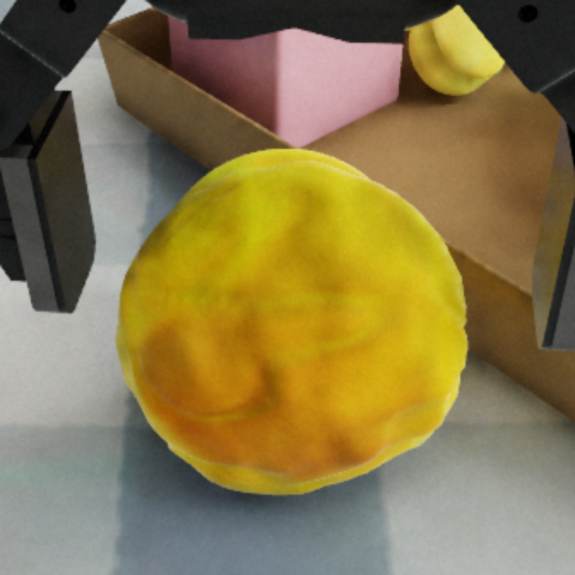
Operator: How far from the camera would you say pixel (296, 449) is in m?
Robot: 0.177m.
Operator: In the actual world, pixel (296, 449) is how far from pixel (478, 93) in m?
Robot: 0.167m.
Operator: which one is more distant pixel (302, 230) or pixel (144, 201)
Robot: Pixel (144, 201).
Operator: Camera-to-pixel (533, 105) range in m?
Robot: 0.304m.
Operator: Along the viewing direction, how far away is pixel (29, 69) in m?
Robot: 0.152m.
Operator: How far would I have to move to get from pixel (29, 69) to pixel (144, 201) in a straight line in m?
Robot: 0.124m.
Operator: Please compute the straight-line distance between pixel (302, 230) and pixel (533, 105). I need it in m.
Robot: 0.158m.
